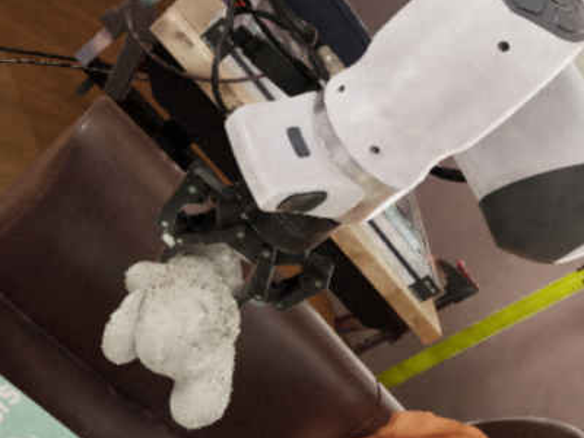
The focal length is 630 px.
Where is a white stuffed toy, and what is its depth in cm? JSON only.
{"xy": [189, 302], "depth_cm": 43.5}
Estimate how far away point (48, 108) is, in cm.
178.3
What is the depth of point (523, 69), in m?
0.32
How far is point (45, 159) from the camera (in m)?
0.70
